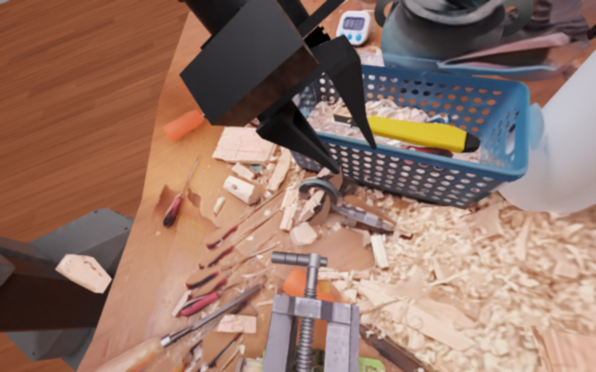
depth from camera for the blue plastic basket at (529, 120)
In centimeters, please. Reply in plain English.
I'd estimate 25.7 centimetres.
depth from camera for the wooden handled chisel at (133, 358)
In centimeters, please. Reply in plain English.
I'd estimate 31.4 centimetres.
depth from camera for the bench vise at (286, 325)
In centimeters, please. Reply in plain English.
I'd estimate 23.2 centimetres.
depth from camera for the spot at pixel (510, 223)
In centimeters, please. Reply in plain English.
I'd estimate 31.4 centimetres.
